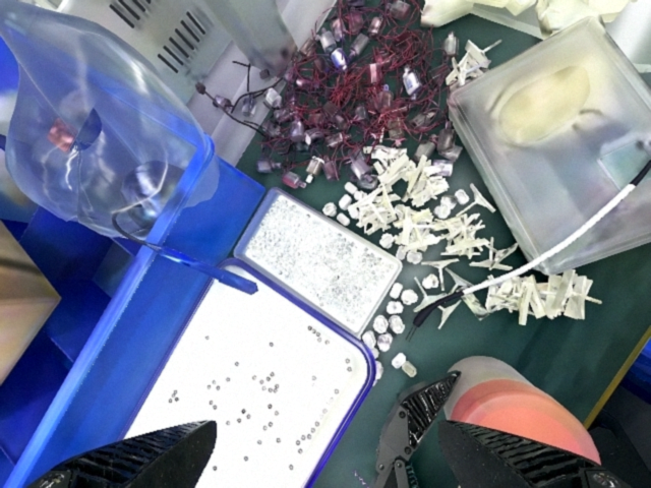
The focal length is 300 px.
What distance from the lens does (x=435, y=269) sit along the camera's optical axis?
302 mm

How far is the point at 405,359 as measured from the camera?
0.29m

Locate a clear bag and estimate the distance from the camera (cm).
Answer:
(105, 162), 22.8 cm

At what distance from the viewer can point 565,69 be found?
0.824ft

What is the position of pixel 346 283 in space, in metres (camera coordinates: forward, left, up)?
(0.322, -0.022, -0.042)

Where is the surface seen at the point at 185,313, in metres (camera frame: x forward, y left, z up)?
(0.351, 0.162, -0.081)

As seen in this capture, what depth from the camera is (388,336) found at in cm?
28.9

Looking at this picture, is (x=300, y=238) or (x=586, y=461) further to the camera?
(x=300, y=238)

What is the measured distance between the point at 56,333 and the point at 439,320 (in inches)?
14.79

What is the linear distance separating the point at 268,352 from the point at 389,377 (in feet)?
0.43

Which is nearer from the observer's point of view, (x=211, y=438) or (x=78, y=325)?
(x=211, y=438)

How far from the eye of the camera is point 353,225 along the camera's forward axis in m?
0.33

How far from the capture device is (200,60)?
382 millimetres

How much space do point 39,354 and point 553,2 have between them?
705 millimetres

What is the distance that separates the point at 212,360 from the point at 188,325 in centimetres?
5.0

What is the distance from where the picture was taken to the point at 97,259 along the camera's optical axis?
1.322ft

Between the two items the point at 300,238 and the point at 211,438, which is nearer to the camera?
the point at 211,438

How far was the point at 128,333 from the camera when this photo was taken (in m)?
0.29
